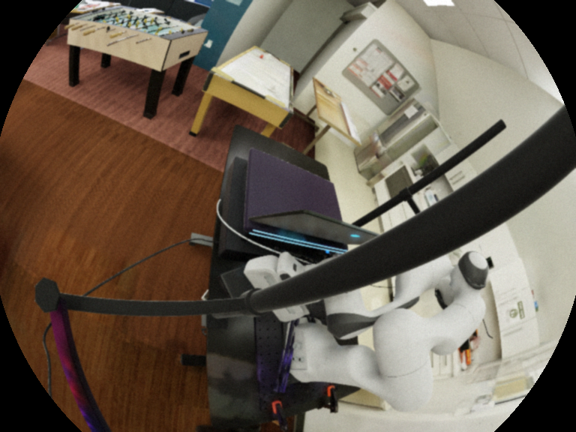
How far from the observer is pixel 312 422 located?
908 millimetres

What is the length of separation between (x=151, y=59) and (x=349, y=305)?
2.02 metres

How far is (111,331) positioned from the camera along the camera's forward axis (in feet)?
2.44

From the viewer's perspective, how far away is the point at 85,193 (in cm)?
95.6

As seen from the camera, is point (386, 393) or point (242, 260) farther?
point (242, 260)

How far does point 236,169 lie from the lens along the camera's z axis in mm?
679

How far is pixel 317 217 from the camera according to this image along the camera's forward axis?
323 mm

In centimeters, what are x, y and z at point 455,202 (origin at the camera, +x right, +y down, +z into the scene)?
(10.0, -0.8, 9.4)

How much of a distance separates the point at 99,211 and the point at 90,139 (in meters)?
0.76

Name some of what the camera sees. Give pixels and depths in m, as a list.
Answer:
- clamp (281, 415): 0.382 m
- laptop (310, 197): 0.687 m

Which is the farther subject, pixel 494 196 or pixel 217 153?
pixel 217 153

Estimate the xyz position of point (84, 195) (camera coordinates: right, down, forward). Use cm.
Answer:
(-145.2, -14.7, 94.9)

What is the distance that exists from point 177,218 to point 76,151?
1147mm

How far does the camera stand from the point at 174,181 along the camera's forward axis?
1.46 m

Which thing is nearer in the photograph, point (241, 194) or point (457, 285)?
point (457, 285)

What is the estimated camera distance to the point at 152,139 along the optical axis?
1.49 metres

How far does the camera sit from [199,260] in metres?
1.31

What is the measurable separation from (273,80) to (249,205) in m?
1.67
